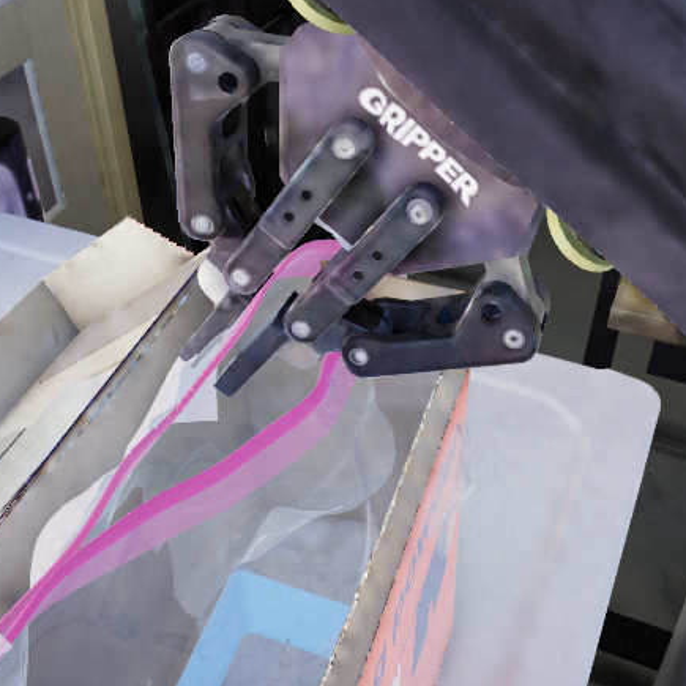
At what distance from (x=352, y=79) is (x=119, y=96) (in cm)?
129.3

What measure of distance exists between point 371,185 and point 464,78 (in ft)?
0.37

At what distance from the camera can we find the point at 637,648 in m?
1.36

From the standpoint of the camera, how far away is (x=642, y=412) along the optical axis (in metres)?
0.59

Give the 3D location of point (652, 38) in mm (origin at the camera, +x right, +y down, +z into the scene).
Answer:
(49, -48, 148)

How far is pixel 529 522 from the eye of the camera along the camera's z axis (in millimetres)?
529

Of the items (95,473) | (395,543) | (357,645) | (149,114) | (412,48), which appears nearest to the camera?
(412,48)

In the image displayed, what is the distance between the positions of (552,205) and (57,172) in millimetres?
1353

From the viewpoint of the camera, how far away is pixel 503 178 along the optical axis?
219 millimetres

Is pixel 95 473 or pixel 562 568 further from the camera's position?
pixel 562 568

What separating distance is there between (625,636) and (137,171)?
3.442ft

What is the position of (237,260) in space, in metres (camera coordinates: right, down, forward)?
(-0.031, -0.024, 0.277)

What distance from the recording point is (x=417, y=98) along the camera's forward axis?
0.21 meters

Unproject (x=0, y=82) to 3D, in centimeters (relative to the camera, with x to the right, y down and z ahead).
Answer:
(-45.3, -34.4, 125.9)

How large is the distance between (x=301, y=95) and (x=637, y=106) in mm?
122

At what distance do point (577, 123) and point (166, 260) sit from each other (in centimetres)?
27.7

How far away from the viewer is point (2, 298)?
0.69m

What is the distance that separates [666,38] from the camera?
0.15 m

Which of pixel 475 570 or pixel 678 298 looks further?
pixel 475 570

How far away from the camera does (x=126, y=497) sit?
33.4cm

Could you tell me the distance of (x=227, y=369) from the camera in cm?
30.3

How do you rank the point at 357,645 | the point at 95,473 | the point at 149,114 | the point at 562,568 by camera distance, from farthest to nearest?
1. the point at 149,114
2. the point at 562,568
3. the point at 95,473
4. the point at 357,645

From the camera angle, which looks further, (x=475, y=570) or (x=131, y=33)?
(x=131, y=33)
